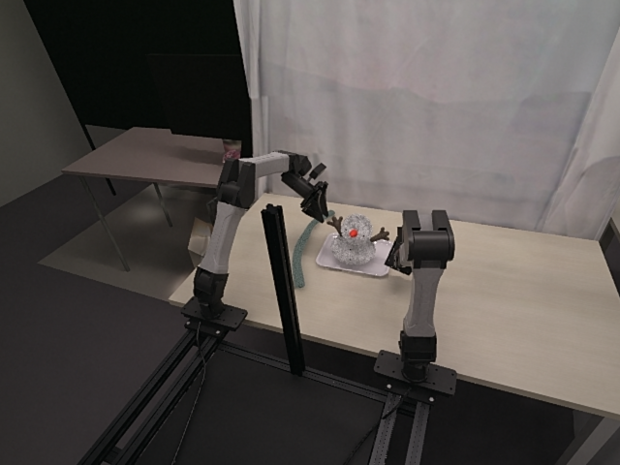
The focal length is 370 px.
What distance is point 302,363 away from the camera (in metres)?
0.996

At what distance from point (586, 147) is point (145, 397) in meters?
1.518

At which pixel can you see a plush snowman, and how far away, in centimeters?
(355, 232), 121.7 centimeters

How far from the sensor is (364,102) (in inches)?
54.55

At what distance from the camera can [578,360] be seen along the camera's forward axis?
0.959 meters

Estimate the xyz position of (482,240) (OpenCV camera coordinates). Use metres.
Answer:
(0.656, 0.031, 1.380)

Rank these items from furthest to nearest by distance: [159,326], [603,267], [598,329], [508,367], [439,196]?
[159,326] > [439,196] > [603,267] > [598,329] > [508,367]

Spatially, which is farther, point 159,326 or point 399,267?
point 159,326

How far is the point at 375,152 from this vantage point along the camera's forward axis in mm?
1485

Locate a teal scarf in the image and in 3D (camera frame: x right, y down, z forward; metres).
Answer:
(297,278), at (-0.039, 0.156, 1.275)

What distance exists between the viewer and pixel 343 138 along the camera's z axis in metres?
1.497

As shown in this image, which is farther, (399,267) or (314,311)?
(314,311)

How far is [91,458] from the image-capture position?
2.841ft

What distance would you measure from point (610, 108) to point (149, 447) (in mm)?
1577

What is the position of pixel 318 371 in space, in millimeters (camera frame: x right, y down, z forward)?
(24, 377, 1017)

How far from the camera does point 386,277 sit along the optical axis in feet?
4.160

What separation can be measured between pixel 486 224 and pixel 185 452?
1.296 metres

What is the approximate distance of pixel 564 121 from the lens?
118.4cm

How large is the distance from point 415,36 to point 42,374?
7.496 ft
